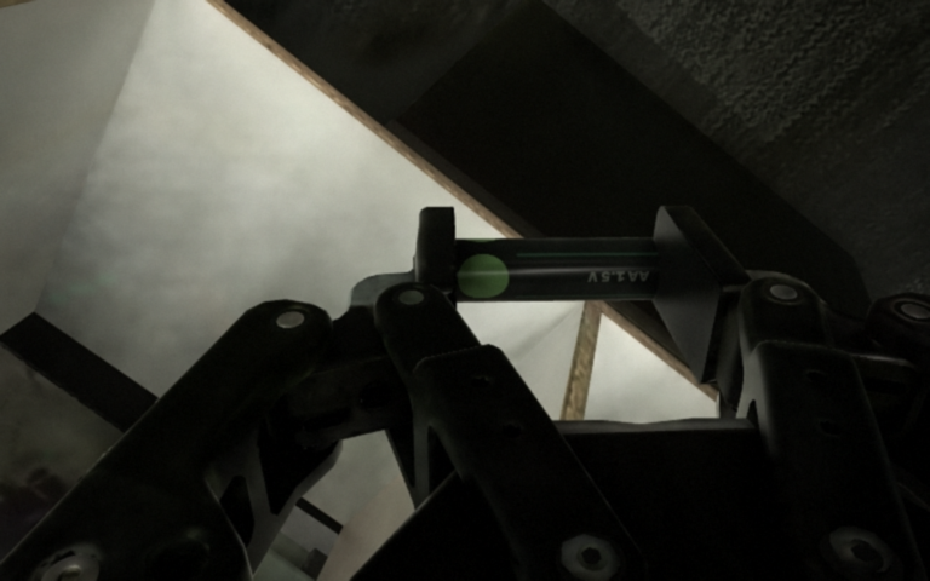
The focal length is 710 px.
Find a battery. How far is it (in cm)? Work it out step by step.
Location: (549, 268)
Opposite edges: (557, 238), (557, 301)
Size in pixels = 301 - 238 = 63 px
True size ≈ 1.4 cm
Depth = focal length × true size / size in pixels = 710 × 1.4 / 63 = 15.8 cm
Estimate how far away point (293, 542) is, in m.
1.120
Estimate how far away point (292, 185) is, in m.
0.421
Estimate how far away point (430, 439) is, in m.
0.092
